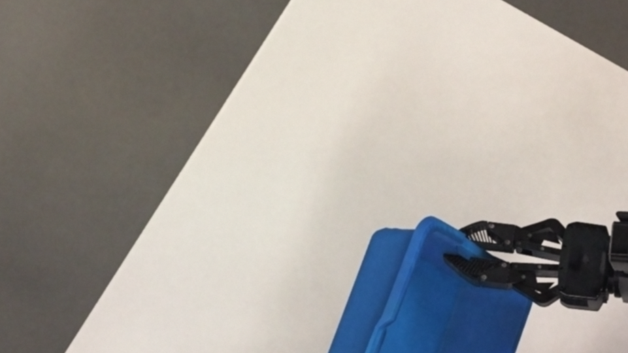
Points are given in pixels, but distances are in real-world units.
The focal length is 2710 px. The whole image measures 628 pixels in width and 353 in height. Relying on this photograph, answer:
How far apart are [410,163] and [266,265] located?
203mm

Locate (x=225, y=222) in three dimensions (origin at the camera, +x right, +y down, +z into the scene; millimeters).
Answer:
(-102, 53, 3100)

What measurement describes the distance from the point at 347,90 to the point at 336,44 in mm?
58

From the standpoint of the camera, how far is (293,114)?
3.131 m

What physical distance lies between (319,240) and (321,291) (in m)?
0.059

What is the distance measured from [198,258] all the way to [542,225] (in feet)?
1.522

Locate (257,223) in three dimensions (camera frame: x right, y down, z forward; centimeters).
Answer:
(-6.5, 5.4, 309.8)

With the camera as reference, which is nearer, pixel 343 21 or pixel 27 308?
pixel 343 21

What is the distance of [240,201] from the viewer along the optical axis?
10.191ft

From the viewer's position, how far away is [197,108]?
3946 millimetres

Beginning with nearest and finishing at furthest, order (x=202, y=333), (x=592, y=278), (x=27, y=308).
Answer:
(x=592, y=278) < (x=202, y=333) < (x=27, y=308)

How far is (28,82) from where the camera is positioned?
13.013 feet

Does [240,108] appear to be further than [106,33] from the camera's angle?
No

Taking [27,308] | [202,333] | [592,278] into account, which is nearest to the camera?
[592,278]

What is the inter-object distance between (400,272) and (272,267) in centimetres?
39.8

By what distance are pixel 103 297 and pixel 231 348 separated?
158 millimetres

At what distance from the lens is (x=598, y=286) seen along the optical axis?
2.765 m

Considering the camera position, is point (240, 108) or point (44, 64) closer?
point (240, 108)

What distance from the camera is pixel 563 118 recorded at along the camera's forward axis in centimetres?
311.6

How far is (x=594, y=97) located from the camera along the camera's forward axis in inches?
122.89

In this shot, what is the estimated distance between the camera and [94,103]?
12.971 ft

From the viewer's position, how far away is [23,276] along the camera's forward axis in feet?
12.751

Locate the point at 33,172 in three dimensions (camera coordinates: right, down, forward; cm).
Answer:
(-40.6, -0.5, 392.8)
